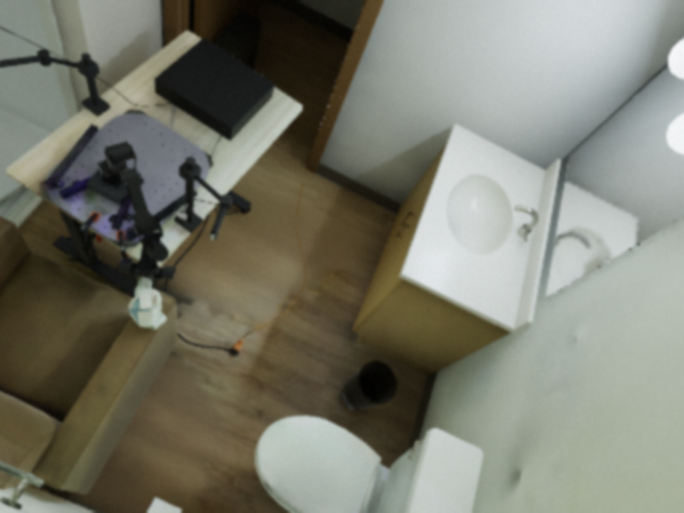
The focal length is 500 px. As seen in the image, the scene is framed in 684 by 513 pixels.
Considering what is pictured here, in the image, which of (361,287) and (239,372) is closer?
(239,372)

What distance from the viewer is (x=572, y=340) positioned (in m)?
1.67

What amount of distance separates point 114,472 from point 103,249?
1100 millimetres

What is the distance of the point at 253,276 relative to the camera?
9.125 ft

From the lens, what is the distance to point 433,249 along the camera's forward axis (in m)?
2.13

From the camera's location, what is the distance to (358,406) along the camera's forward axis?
2.55 m

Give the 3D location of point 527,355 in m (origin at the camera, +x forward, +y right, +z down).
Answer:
(1.903, 0.710, 0.376)

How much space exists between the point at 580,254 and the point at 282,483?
1434 millimetres

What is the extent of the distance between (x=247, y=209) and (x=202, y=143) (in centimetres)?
72.2

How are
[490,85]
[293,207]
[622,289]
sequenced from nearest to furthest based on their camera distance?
1. [622,289]
2. [490,85]
3. [293,207]

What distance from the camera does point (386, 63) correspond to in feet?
7.80

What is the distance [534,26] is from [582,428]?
5.016 feet

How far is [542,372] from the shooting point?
69.07 inches

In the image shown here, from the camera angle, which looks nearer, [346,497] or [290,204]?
[346,497]

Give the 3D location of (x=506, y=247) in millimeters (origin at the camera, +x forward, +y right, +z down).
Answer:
(2250, 745, -40)

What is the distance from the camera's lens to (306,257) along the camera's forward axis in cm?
292.8

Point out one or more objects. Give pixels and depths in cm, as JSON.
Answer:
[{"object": "toilet", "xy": [287, 465], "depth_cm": 196.4}, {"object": "black waste bin", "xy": [382, 387], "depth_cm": 259.3}]

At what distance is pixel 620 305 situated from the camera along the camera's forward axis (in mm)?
1520
